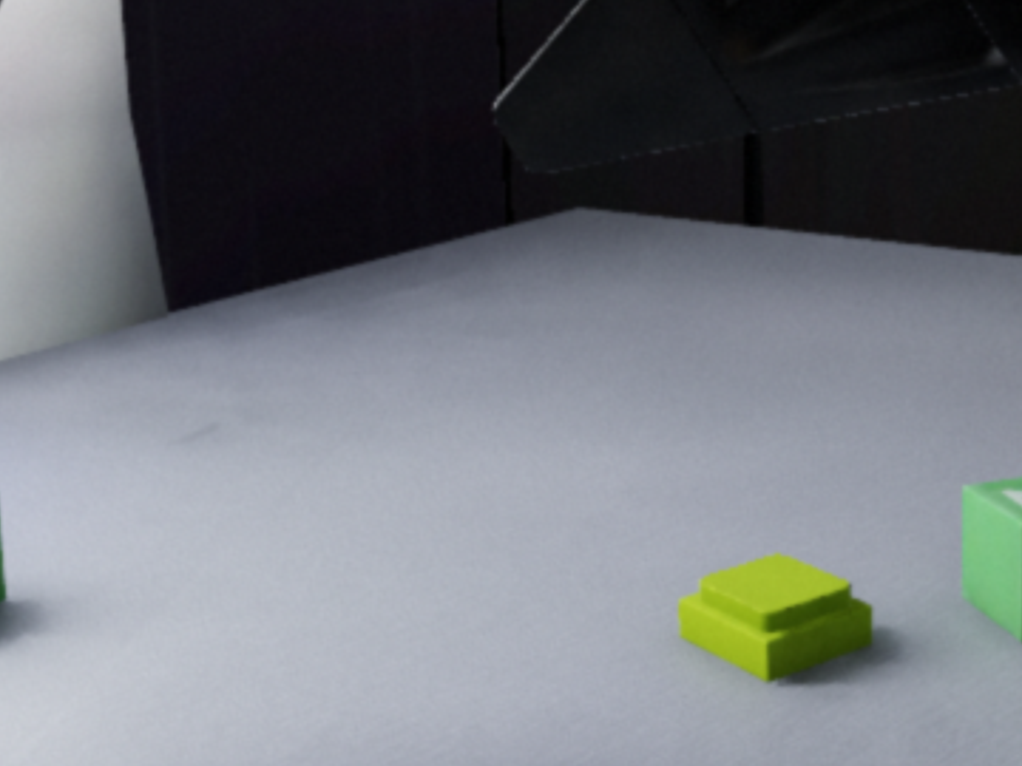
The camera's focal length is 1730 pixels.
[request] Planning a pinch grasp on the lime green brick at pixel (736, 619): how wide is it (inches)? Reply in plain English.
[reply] The width of the lime green brick at pixel (736, 619) is 1.5 in.
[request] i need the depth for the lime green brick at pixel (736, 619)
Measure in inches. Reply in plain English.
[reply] From the viewpoint of this photo, the lime green brick at pixel (736, 619) is 15.2 in away.
